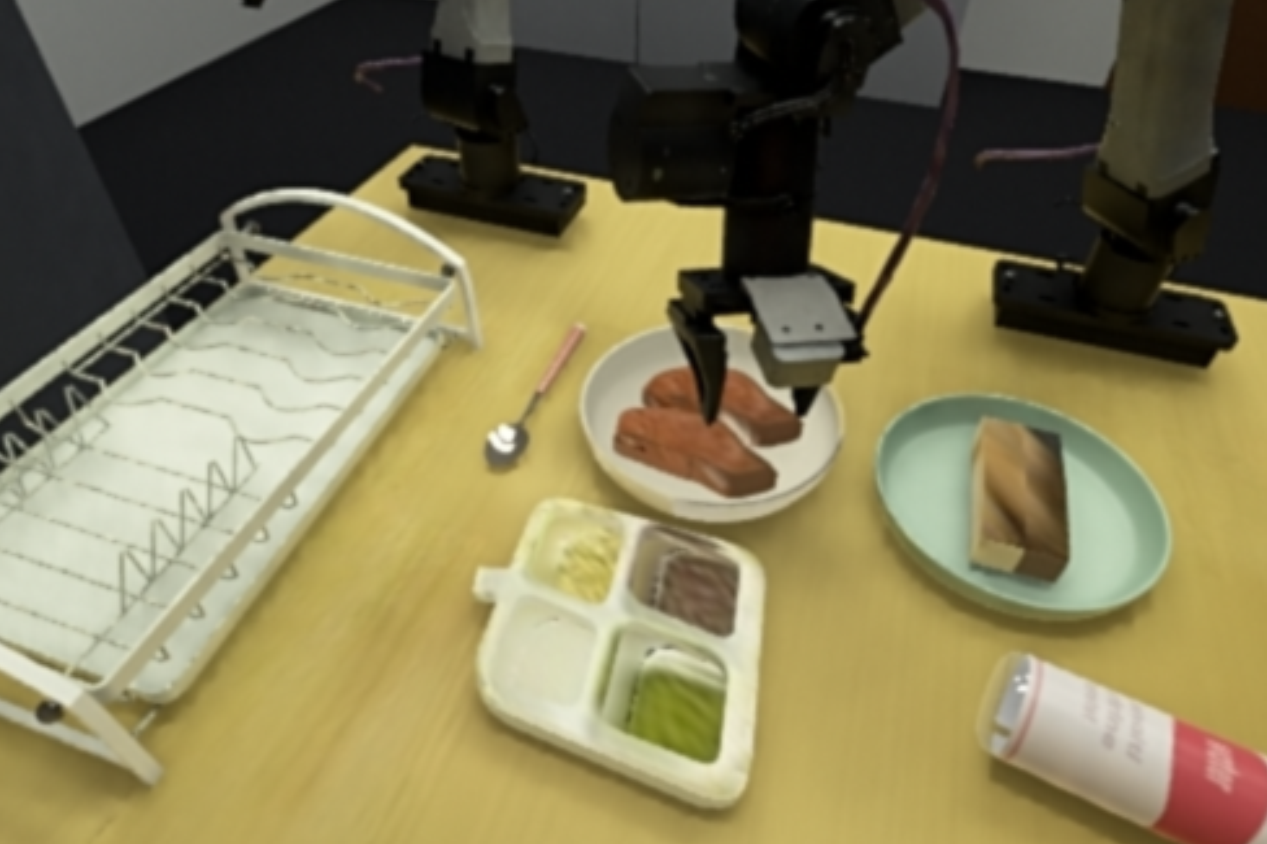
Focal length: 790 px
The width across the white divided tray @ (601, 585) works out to 7 inches.
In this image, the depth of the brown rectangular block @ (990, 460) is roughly 23 inches.
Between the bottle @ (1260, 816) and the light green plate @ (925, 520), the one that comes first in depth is the bottle.
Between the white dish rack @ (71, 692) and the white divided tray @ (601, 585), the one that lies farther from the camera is the white divided tray.
